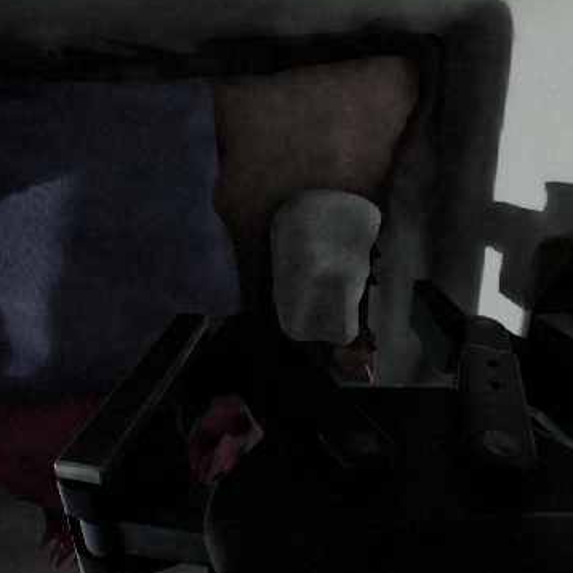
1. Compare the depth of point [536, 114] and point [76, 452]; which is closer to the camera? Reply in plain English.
Between point [536, 114] and point [76, 452], the one more in the foreground is point [76, 452].
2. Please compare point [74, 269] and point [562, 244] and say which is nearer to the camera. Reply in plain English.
Of point [74, 269] and point [562, 244], the shallower in depth is point [74, 269].
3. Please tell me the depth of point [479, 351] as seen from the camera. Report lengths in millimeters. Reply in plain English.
The z-distance from the camera to point [479, 351] is 104 millimetres.
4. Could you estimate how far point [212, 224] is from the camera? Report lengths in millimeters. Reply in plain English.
From where the picture was taken, point [212, 224] is about 174 millimetres away.
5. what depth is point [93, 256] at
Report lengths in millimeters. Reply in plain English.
In camera coordinates, point [93, 256] has a depth of 178 millimetres.
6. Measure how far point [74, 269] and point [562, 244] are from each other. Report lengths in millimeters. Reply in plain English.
Between point [74, 269] and point [562, 244], the distance is 292 millimetres.
